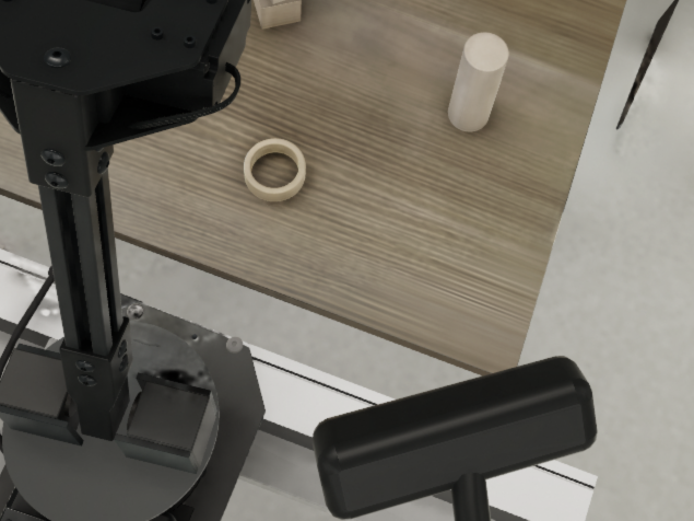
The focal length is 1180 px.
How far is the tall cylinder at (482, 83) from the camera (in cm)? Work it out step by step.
Physical size ≈ 2.9 cm
Edges: (457, 75), (498, 88)
Size in pixels = √((498 − 457)² + (88 − 75)²) = 43 px
Distance from the camera = focal length × physical size / size in pixels = 1180 × 2.9 / 43 = 79.6 cm
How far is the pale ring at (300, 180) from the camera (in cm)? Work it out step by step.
Physical size ≈ 4.2 cm
Edges: (274, 137), (274, 201)
Size in pixels = 201 − 137 = 64 px
Distance from the camera = focal length × physical size / size in pixels = 1180 × 4.2 / 64 = 77.4 cm
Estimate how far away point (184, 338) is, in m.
0.74
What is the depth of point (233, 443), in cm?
71.3
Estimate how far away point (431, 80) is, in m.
0.85
